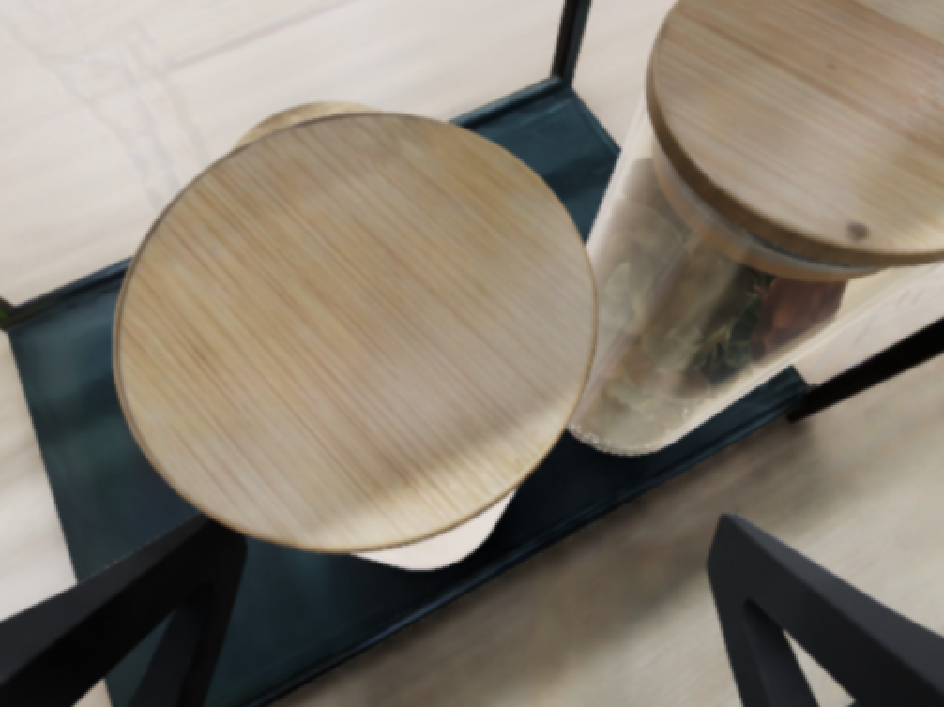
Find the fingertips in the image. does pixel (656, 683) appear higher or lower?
Lower.
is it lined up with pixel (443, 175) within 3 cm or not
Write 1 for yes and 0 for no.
0
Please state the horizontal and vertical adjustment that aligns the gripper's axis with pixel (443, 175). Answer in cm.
Left: 0.6 cm / up: 6.4 cm.
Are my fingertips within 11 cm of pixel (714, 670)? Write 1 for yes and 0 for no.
0
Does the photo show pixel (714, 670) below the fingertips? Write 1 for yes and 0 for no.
1.
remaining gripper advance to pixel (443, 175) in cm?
About 0.9 cm.
